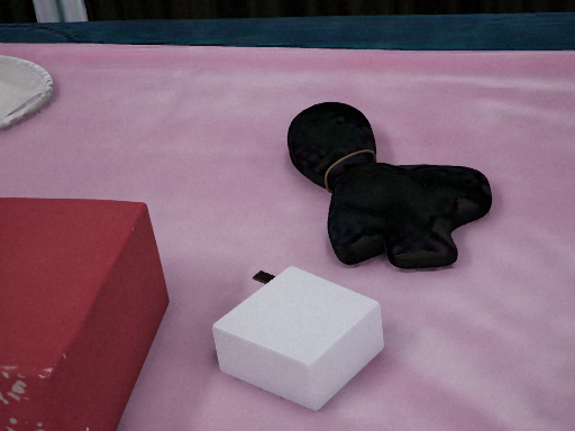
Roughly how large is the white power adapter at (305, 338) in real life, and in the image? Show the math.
Real span ≈ 6.0 cm
Edges: (234, 308), (366, 364)
Span in pixels = √((366 − 234)² + (364 − 308)²) = 143 px
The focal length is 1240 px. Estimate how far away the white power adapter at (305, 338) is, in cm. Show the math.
Depth = focal length × real span ÷ span in pixels = 1240 × 6.0 ÷ 143 = 52.0 cm
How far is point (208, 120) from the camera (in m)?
0.717
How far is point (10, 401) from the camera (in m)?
0.466
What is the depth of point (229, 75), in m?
0.762
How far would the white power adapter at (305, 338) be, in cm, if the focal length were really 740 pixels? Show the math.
Depth = focal length × real span ÷ span in pixels = 740 × 6.0 ÷ 143 = 31.0 cm
